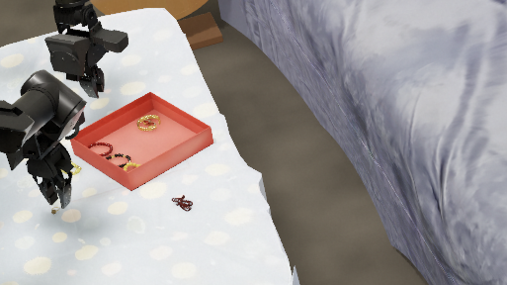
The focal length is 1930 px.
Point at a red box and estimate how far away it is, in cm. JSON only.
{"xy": [184, 141], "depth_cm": 439.0}
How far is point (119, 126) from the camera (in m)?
4.573
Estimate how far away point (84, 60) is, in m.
4.425
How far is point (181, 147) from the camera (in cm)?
439.0
